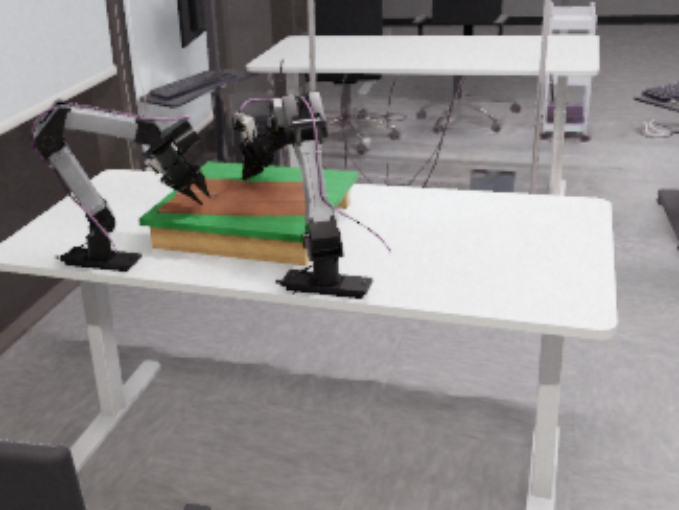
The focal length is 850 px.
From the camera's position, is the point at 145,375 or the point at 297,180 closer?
the point at 297,180

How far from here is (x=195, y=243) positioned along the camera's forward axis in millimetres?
2238

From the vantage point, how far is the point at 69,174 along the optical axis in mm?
2059

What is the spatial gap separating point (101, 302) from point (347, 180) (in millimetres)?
897

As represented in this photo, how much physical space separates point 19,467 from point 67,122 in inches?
45.54

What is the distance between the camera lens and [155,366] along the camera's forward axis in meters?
3.111

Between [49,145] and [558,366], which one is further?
[558,366]

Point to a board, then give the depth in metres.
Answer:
(285,247), 2.164 metres

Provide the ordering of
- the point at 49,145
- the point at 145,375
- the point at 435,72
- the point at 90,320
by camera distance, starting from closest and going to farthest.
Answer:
the point at 49,145
the point at 90,320
the point at 145,375
the point at 435,72

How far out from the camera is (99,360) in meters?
2.748

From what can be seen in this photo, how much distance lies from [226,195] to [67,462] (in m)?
1.382

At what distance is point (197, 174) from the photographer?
220.4 centimetres

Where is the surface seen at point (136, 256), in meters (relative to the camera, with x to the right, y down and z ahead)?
(-0.530, 0.004, 2.194)

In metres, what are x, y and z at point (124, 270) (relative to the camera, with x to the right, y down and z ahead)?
(-0.555, 0.042, 2.160)

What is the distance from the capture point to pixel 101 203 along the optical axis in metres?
2.114

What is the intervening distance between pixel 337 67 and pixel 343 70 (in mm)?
32

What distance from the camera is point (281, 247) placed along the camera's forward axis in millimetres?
2167

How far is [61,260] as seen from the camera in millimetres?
2195
